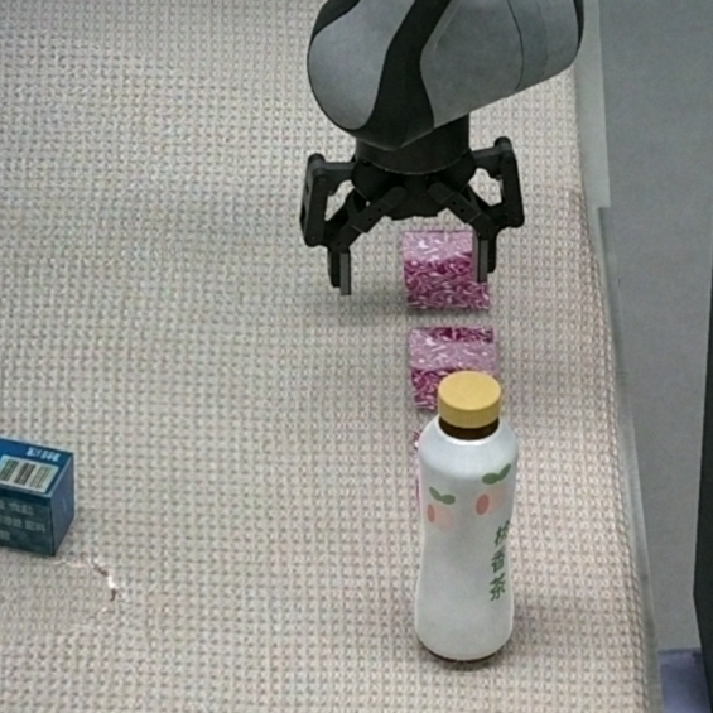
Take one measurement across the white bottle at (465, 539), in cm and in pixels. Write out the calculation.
Real size ≈ 5.2 cm
Edges: (422, 538), (508, 540)
Size in pixels = √((508 - 422)² + (540 - 538)²) = 86 px
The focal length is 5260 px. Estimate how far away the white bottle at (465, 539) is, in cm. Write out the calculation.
Distance = focal length × real size / size in pixels = 5260 × 5.2 / 86 = 318.0 cm
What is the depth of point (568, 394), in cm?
348.3
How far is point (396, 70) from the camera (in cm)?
320.0
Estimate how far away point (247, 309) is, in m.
3.543
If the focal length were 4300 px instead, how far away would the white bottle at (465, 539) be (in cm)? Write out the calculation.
Distance = focal length × real size / size in pixels = 4300 × 5.2 / 86 = 260.0 cm
